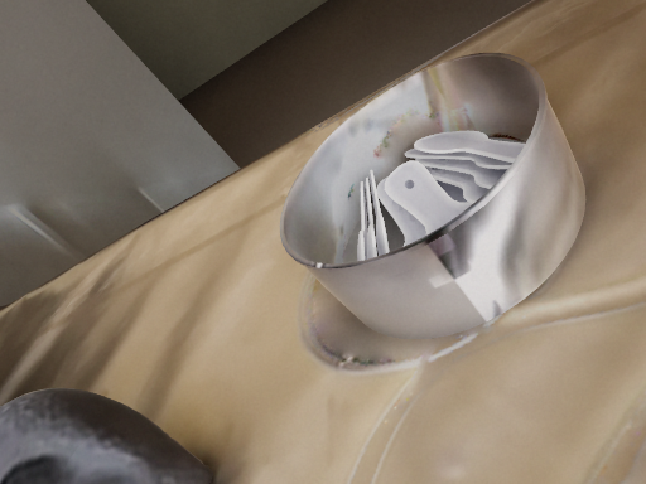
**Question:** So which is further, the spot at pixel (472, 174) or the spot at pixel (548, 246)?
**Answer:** spot at pixel (472, 174)

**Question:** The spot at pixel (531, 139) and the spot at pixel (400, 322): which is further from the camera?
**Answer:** spot at pixel (400, 322)

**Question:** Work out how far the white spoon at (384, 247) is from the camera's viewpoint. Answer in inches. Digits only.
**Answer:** 8

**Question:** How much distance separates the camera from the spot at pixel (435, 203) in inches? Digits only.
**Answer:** 8

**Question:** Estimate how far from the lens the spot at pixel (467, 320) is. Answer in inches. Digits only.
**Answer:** 7

